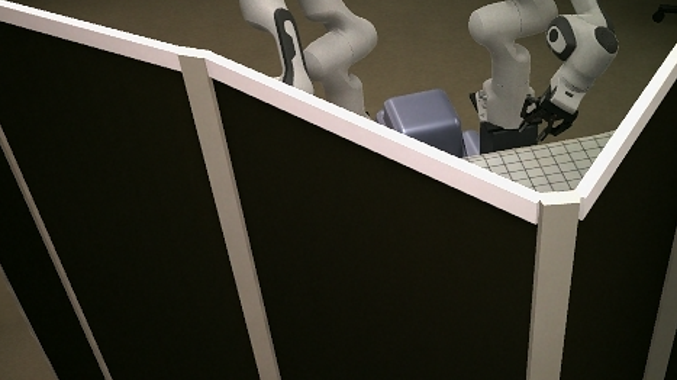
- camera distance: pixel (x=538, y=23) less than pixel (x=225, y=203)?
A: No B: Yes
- A: No
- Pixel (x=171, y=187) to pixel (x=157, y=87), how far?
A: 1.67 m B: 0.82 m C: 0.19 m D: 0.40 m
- C: 0.19 m
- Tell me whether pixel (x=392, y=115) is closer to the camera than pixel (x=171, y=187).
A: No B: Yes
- A: No
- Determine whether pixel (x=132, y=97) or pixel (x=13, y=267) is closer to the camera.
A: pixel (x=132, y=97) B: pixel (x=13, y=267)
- A: pixel (x=132, y=97)
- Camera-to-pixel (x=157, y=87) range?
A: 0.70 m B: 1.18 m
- B: 1.18 m
